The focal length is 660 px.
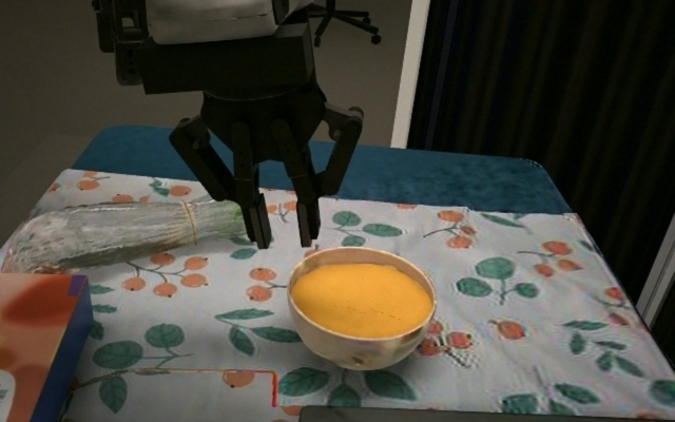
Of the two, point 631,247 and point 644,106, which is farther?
point 631,247

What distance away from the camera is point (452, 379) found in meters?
0.523

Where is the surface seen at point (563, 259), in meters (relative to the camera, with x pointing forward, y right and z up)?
(0.688, 0.237, -0.050)

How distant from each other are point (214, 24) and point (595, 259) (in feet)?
1.694

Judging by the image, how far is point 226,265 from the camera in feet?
2.050

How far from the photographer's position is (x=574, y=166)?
982 mm

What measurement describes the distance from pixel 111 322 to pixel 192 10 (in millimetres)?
314

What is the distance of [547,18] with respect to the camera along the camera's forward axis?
90.0 centimetres

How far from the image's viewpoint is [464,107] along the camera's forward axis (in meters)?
1.001

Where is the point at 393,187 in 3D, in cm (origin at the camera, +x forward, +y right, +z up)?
(79.1, 6.8, 2.9)

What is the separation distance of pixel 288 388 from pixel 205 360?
0.071 meters

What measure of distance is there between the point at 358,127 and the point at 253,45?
11.0 cm

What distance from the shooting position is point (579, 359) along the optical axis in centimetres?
55.7

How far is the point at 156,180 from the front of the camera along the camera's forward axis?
29.54 inches

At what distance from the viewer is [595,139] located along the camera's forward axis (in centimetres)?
95.1

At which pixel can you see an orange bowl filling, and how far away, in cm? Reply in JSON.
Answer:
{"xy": [365, 305], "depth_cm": 52.8}

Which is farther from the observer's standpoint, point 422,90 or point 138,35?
point 422,90
